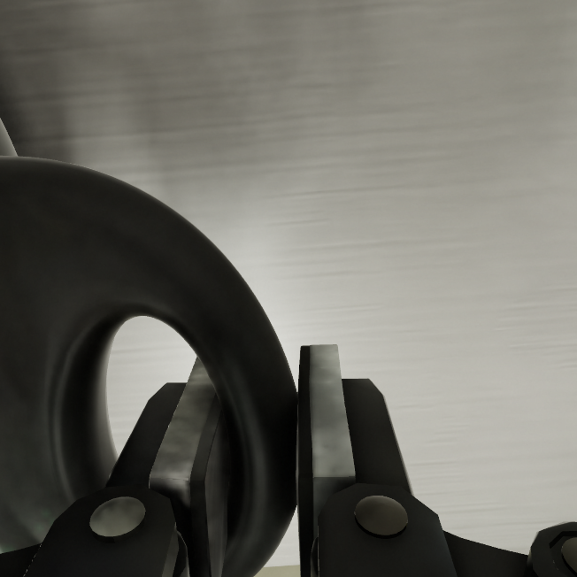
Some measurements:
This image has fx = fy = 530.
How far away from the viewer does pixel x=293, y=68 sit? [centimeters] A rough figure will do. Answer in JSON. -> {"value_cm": 16}
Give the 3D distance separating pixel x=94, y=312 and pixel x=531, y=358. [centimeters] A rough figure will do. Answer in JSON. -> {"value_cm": 17}
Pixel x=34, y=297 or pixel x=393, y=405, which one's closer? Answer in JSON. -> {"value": "pixel x=34, y=297"}
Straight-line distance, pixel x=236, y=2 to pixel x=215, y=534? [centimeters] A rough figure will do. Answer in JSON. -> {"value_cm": 14}
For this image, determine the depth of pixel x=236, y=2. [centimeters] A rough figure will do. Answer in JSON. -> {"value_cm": 15}
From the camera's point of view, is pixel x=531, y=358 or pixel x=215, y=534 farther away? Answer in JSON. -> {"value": "pixel x=531, y=358"}
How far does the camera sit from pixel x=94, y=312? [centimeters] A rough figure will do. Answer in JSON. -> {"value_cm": 7}
